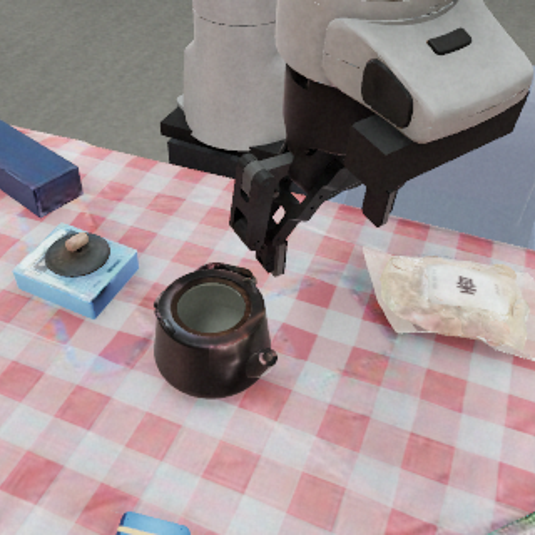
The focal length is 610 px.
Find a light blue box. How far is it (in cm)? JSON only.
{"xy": [117, 266], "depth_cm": 54.9}
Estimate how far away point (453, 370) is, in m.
0.492
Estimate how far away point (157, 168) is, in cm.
70.3
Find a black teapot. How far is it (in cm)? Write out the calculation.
Position in the image: (209, 353)
Opposite edges: (195, 270), (225, 397)
Apparent span = sqrt((225 - 195)^2 + (397 - 270)^2) = 130 px
True span ≈ 10.2 cm
Depth = focal length * true span / apparent span = 610 * 10.2 / 130 = 47.9 cm
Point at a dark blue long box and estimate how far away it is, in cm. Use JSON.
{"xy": [40, 206], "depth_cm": 63.1}
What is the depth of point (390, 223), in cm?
62.6
